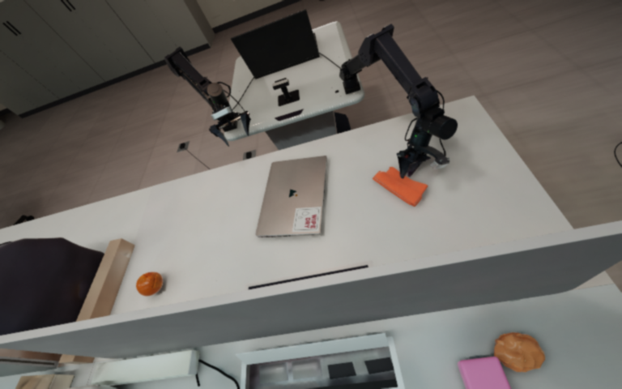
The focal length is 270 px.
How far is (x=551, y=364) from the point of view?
551 millimetres

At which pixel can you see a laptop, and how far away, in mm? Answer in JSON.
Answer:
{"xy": [305, 195], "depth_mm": 945}

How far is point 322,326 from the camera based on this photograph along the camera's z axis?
66.9 centimetres

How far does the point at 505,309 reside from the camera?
62.3cm

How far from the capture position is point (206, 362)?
2.449ft

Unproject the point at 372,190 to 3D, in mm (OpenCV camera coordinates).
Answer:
(204, -15, 907)

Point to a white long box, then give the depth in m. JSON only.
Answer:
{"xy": [169, 361], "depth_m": 0.739}

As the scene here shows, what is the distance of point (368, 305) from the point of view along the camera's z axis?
1.796ft

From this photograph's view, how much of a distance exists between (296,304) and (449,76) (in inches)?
91.71

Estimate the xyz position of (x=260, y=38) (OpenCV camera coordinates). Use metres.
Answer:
(-0.244, -0.752, 1.313)

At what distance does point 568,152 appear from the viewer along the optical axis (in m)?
1.553

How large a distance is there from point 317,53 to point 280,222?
0.999 metres

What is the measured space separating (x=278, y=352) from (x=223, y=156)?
205.3 cm

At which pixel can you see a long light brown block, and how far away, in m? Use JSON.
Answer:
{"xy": [103, 288], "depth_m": 0.926}

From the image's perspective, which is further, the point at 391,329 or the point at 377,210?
the point at 377,210

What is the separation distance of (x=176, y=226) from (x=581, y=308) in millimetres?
1218

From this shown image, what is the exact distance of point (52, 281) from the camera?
0.859 meters

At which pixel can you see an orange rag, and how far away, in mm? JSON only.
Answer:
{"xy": [408, 194], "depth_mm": 823}

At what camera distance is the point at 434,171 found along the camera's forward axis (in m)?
0.878

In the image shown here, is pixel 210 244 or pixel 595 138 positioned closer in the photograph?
pixel 210 244

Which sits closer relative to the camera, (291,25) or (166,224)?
(166,224)
